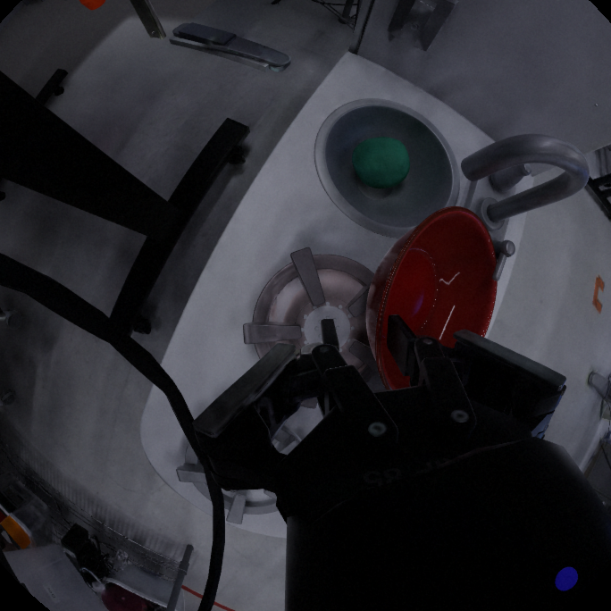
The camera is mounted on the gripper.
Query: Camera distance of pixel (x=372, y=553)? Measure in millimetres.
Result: The depth is 28mm.
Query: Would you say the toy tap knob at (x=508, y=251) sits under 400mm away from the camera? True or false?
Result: true
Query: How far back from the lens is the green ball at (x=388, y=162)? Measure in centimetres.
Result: The camera is 25.5cm from the green ball at (x=388, y=162).
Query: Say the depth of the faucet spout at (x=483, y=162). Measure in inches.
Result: Approximately 5.6in.
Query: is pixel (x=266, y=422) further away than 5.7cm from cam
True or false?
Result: true
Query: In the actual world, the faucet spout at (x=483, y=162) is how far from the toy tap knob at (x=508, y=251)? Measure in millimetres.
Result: About 94mm apart.
